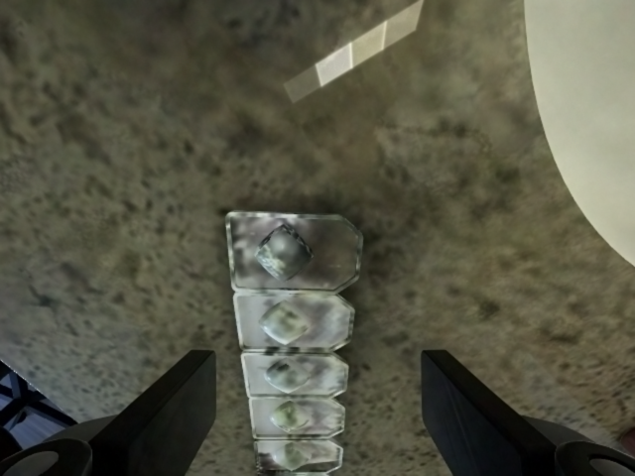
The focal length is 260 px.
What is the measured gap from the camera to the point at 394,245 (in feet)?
0.308

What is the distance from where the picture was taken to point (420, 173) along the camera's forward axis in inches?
3.35

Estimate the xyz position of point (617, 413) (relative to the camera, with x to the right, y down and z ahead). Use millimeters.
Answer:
(145, 85, 127)

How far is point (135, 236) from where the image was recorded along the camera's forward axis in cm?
9.1

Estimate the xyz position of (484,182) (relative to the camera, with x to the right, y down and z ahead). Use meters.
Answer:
(0.055, -0.018, 0.087)

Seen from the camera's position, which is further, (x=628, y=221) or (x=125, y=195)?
(x=628, y=221)

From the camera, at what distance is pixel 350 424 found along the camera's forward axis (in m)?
0.127

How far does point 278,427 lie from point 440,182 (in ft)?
0.424

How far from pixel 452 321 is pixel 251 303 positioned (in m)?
0.080

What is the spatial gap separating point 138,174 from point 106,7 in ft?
0.139

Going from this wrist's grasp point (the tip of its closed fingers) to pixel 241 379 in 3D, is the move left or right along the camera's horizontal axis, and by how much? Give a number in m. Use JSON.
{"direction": "left", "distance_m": 0.034}

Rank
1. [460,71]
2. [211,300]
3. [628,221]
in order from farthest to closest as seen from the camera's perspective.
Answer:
[628,221] → [211,300] → [460,71]

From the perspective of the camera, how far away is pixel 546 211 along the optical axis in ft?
0.297

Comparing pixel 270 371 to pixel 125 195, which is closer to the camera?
pixel 125 195

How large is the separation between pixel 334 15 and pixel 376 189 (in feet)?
0.160

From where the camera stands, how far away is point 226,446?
0.429 ft

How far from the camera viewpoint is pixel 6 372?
44.4 centimetres

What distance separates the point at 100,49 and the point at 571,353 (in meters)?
0.201

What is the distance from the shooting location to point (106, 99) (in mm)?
76

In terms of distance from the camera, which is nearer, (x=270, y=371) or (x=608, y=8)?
(x=270, y=371)

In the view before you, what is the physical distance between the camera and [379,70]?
0.075 metres

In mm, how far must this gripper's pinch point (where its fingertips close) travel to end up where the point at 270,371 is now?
32

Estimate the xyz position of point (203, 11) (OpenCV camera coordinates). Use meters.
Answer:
(-0.030, -0.059, 0.069)

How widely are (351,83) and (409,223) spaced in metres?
0.048

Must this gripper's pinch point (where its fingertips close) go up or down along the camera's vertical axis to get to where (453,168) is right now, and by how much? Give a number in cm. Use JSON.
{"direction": "up", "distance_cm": 6.6}

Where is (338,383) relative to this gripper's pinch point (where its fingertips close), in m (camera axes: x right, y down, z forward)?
(0.009, 0.019, 0.030)

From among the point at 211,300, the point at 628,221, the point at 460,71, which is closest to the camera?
the point at 460,71
